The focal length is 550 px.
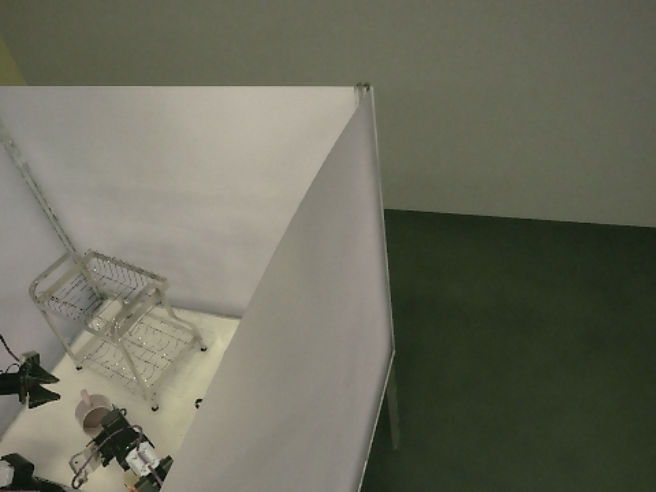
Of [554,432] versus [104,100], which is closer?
[104,100]

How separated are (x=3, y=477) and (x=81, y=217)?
0.874 metres

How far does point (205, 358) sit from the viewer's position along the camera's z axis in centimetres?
191.1

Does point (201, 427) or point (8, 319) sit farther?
point (8, 319)

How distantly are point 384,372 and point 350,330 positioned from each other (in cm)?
55.5

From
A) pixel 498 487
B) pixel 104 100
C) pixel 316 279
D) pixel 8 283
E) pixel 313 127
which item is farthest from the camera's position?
pixel 498 487

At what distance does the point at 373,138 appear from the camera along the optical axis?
1.350 m

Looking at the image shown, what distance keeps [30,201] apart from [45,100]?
44.9 cm

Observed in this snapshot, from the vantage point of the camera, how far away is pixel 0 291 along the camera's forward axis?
70.78 inches

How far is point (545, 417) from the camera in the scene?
240.7cm

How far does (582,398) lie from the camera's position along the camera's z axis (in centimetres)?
245.3

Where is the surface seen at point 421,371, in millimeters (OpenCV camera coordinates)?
(449, 602, 2659)

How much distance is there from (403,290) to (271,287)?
2291 millimetres

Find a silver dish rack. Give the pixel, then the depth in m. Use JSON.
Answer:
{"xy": [160, 294], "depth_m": 1.661}

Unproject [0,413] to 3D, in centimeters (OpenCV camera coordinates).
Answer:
(-113.5, 58.0, 184.8)

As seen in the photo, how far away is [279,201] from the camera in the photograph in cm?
160.2

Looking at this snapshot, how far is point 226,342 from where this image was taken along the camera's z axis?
195.5 cm

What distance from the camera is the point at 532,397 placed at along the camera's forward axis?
2487mm
